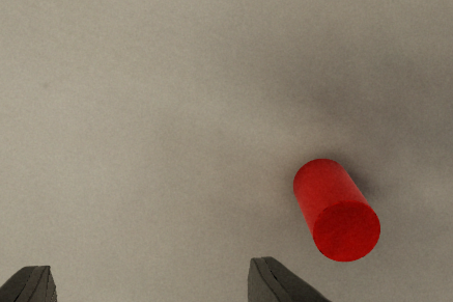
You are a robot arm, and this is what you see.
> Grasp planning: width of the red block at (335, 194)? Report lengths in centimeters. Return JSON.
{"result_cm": 2.3}
